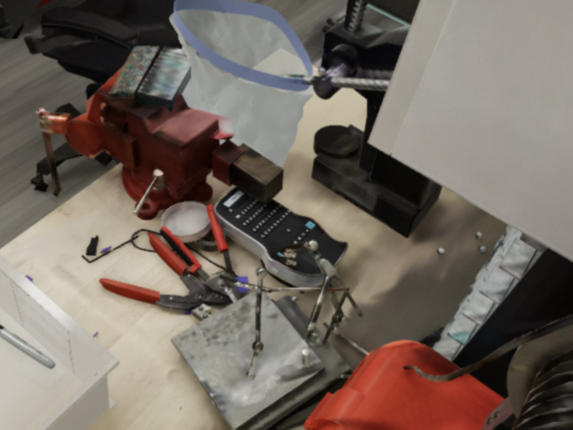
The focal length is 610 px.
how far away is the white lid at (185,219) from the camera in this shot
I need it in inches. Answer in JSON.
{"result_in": 36.7}
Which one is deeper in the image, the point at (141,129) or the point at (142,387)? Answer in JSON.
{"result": "point at (141,129)"}
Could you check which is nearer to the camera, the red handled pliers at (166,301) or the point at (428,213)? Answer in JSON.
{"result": "red handled pliers at (166,301)"}
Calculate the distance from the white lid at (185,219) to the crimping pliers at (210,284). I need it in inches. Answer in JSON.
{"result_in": 5.1}
